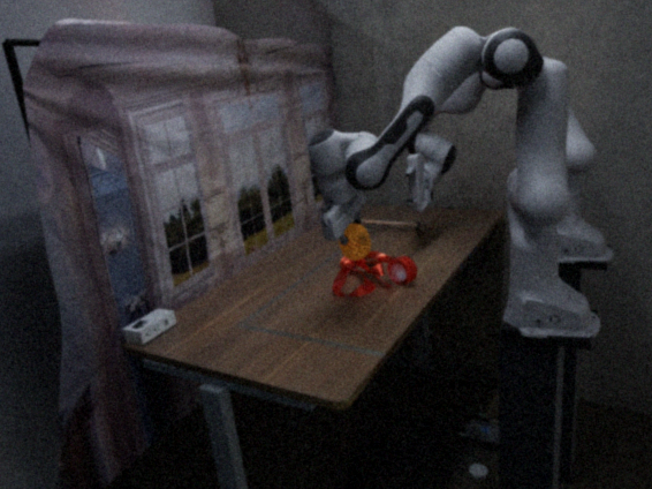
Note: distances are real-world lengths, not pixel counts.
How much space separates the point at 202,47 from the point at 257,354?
3.242 ft

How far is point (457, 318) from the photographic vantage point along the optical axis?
2657 millimetres

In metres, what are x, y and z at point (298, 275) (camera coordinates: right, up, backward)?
(-0.096, -0.108, -1.920)

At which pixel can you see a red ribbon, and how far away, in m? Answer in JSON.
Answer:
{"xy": [404, 270], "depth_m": 1.710}

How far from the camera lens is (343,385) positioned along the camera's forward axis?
124.8 cm

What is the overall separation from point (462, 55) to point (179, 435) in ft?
6.889

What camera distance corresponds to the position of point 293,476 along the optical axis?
2197 millimetres

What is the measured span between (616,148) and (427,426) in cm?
137.0

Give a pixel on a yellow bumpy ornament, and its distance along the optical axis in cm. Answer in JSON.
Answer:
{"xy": [351, 249], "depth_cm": 147.9}

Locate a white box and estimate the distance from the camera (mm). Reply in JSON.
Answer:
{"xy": [136, 333], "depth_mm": 1527}

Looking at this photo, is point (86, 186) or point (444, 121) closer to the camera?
point (86, 186)

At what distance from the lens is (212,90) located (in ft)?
5.910

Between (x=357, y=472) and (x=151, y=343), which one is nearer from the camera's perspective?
(x=151, y=343)

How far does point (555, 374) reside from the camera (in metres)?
1.362

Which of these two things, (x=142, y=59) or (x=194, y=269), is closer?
(x=142, y=59)

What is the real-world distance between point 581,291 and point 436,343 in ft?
3.453

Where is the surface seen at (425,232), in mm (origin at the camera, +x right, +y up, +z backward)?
(401, 49, -2210)

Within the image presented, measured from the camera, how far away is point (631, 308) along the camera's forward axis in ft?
7.346

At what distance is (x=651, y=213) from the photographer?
2098mm

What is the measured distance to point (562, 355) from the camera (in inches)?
57.01
